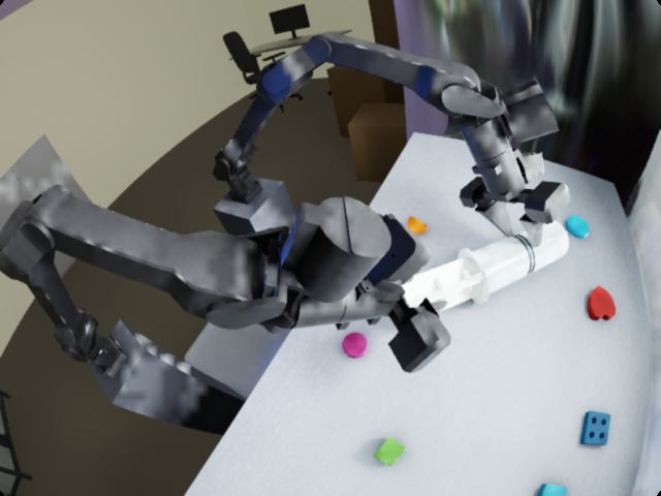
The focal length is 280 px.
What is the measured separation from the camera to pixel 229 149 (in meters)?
0.531

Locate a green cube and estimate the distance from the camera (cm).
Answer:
(390,451), 26.1 cm

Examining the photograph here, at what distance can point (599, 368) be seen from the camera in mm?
256

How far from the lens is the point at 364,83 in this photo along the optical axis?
1754 millimetres

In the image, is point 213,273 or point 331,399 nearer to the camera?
point 213,273

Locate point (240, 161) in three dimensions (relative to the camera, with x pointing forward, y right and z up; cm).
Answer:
(54.6, -18.7, 17.9)

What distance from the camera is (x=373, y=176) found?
70.08 inches

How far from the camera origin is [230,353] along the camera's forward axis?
97.6 centimetres

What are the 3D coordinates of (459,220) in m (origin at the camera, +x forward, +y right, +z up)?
(0.495, 0.243, 0.052)

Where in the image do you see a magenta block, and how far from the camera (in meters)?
(351, 344), 0.373 meters

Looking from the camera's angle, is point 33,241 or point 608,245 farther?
point 608,245

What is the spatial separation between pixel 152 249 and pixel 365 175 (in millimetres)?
1717

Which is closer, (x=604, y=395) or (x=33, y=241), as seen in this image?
(x=33, y=241)

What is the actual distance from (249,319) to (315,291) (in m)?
0.059

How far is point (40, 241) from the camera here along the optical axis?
0.145 metres

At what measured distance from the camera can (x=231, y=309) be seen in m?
0.199

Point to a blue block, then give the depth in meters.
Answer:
[593, 428], 0.202 meters

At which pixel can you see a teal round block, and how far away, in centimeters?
[580, 231], 39.9 centimeters

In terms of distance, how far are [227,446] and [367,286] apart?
1.009 feet

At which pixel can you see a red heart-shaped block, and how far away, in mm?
(599, 306), 302 mm

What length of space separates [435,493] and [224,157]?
675mm

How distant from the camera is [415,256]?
24.2 cm
